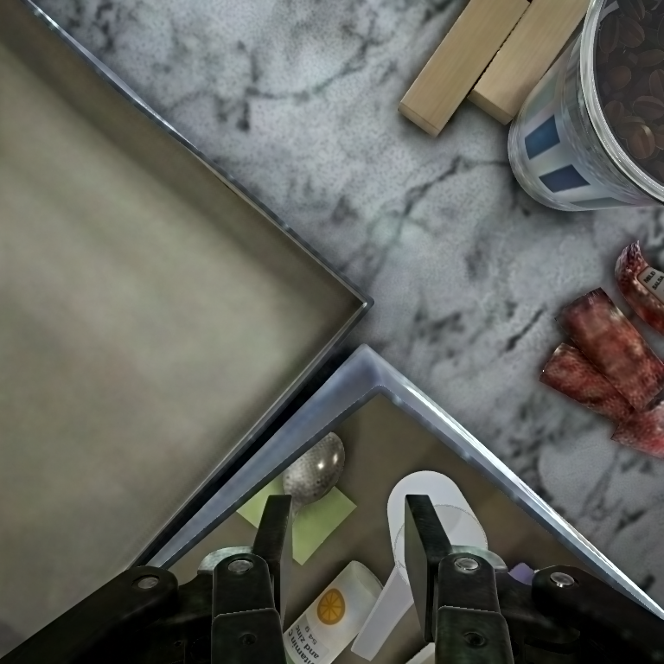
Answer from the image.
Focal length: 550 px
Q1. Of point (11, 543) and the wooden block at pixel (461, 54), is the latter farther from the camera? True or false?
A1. False.

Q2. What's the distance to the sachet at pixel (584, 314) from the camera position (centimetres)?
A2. 29.7 cm.

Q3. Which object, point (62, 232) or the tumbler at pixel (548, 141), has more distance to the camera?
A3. Point (62, 232).

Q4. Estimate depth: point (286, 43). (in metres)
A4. 0.289 m.

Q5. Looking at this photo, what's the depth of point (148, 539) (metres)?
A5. 0.318 m.

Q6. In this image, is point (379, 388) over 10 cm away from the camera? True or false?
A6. True.

